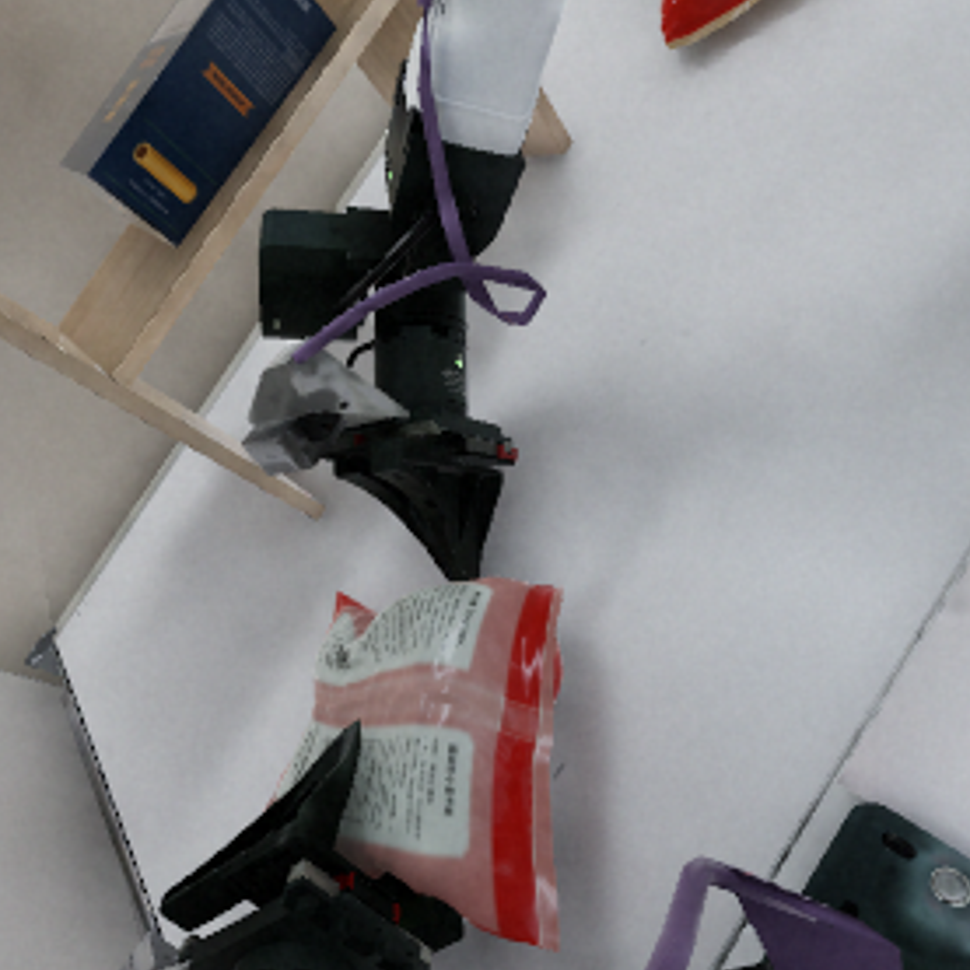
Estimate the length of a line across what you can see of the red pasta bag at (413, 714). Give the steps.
True size ≈ 13.7 cm
Opposite edges: (411, 889), (415, 592)
Size in the image = sqrt((415 - 411)^2 + (889 - 592)^2) = 297 px
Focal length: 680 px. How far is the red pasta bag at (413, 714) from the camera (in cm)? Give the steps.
Distance = focal length * true size / size in the image = 680 * 13.7 / 297 = 31.4 cm
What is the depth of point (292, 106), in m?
0.467
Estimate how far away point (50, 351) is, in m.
0.423
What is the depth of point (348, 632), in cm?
42.7
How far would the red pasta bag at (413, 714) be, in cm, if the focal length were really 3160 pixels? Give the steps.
Distance = focal length * true size / size in the image = 3160 * 13.7 / 297 = 145.8 cm
